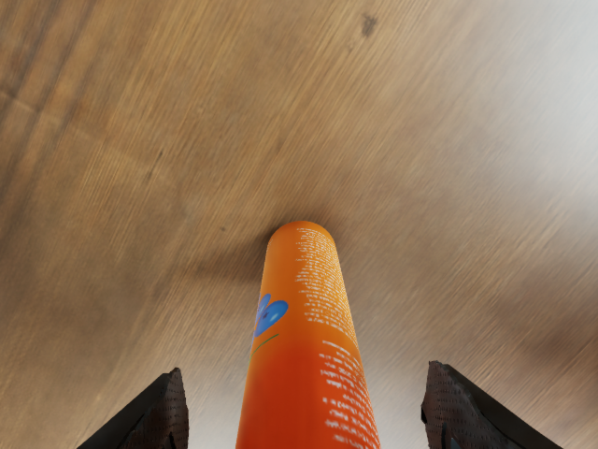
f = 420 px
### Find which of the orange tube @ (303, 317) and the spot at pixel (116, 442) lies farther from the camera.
the orange tube @ (303, 317)

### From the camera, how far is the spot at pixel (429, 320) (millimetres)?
~180 millimetres

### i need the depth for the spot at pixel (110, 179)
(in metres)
~0.158 metres

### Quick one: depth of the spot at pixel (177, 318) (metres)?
~0.179 metres

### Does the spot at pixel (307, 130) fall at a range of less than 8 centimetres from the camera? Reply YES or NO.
NO

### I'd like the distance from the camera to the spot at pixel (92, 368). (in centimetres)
~18.7 centimetres

